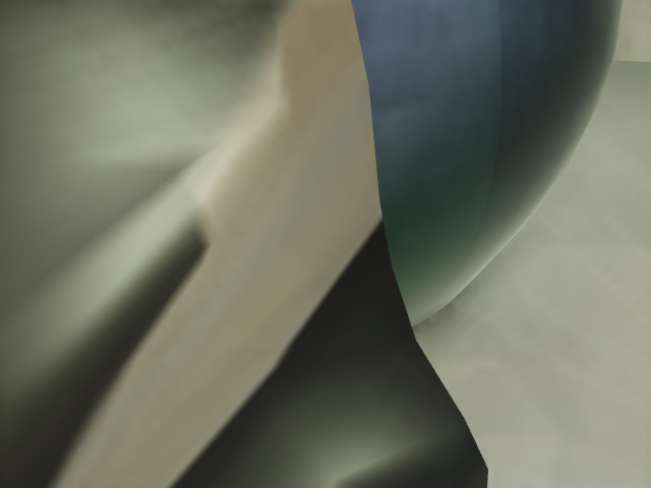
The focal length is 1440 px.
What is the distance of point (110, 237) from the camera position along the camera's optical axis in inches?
3.63

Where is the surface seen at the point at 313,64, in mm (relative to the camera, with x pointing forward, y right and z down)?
(102, -1, -13)

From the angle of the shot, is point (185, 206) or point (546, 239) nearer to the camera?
point (185, 206)

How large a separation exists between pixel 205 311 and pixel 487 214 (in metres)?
0.138

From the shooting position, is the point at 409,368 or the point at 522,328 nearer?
the point at 409,368

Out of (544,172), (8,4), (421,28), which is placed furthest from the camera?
(544,172)

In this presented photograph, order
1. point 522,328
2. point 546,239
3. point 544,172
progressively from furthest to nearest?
1. point 546,239
2. point 522,328
3. point 544,172

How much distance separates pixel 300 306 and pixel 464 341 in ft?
0.521

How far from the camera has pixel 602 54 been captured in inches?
9.24

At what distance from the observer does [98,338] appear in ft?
0.299

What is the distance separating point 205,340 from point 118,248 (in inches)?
0.40

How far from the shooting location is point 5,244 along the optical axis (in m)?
0.088

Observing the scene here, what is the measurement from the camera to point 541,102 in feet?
0.729

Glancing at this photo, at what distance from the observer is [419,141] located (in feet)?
0.696

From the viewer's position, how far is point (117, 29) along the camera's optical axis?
0.300 feet

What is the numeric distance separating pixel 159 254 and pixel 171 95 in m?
0.011

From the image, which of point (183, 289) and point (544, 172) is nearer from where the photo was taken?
point (183, 289)

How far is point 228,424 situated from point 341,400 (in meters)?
0.011

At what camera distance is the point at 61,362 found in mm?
90

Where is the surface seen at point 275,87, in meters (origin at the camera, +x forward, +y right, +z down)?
(0.100, -0.003, -0.011)

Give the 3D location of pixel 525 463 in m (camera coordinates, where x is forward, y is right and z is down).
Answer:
(0.234, 0.032, 0.036)

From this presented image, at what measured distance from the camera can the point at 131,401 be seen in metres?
0.095

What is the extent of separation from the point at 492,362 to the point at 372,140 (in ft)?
0.499
